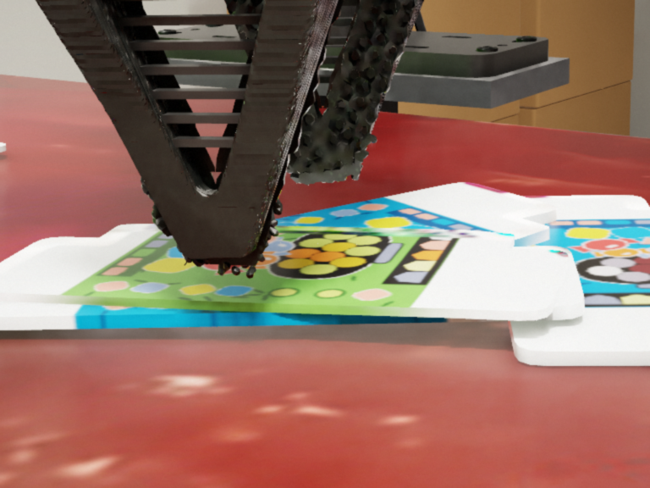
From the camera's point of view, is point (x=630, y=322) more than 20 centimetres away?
yes
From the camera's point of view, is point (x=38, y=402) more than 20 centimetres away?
yes
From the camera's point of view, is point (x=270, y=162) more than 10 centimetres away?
yes
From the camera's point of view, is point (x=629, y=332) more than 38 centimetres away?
no
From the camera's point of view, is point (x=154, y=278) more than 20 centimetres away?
yes
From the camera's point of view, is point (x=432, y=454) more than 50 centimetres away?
no
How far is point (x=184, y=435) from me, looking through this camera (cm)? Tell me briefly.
Roughly 25.8 centimetres.
